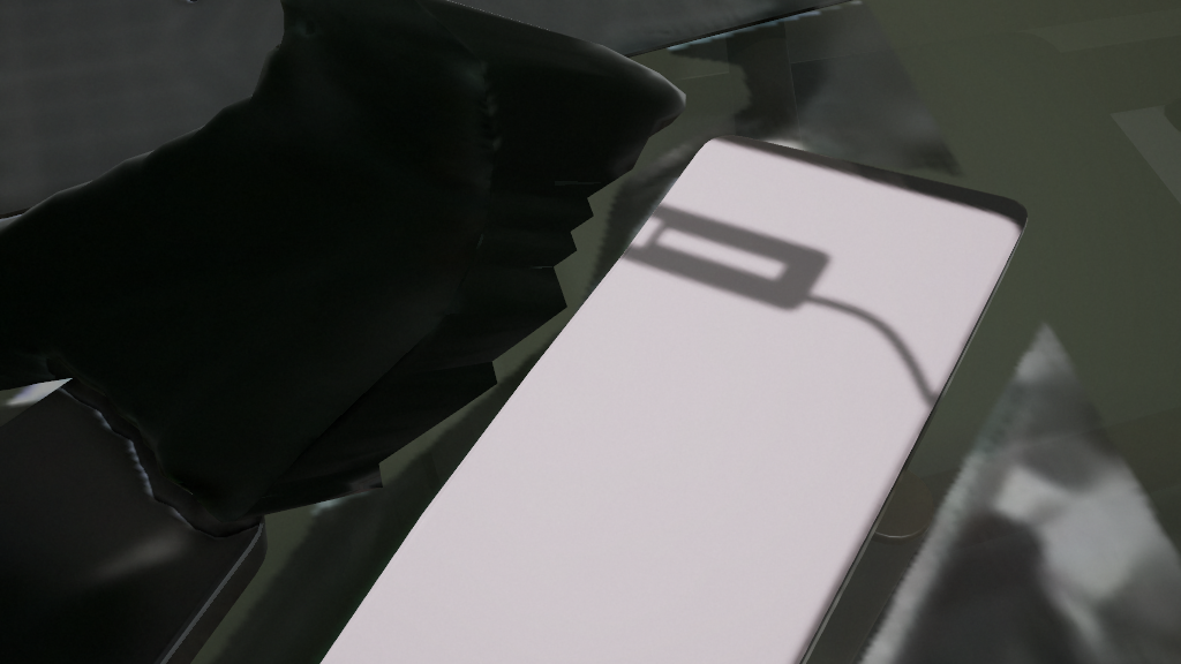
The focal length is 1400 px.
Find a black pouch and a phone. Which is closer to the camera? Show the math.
Black pouch: pixel (224, 319), depth ≈ 20.8 cm
Phone: pixel (745, 302), depth ≈ 23.6 cm
Compare the depths: 20.8 < 23.6
Answer: black pouch
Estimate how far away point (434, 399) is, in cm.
22.5
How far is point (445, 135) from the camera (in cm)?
22.6
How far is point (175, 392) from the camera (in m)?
0.203
